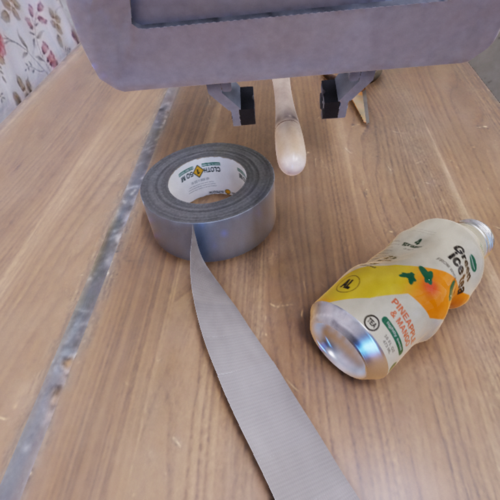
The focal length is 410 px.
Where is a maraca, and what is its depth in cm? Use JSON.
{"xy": [288, 143], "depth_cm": 23.8}
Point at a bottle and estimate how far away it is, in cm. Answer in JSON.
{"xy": [407, 299], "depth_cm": 26.7}
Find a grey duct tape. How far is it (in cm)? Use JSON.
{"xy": [181, 225], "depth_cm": 36.5}
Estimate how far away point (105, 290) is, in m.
0.381
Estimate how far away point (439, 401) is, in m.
0.284
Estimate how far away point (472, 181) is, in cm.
45.0
